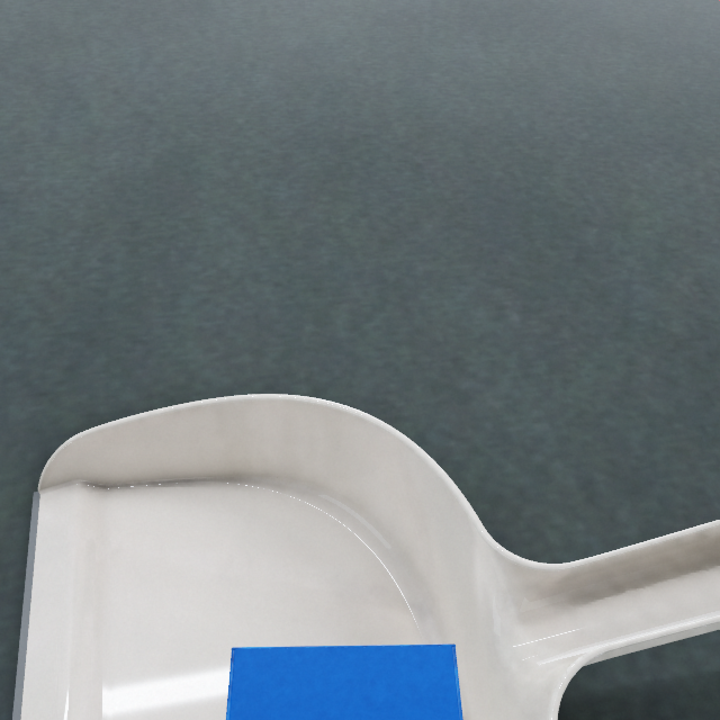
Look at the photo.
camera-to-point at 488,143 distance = 491 millimeters
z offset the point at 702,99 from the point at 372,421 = 282 millimeters
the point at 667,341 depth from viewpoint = 378 millimeters
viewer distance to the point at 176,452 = 298 millimeters
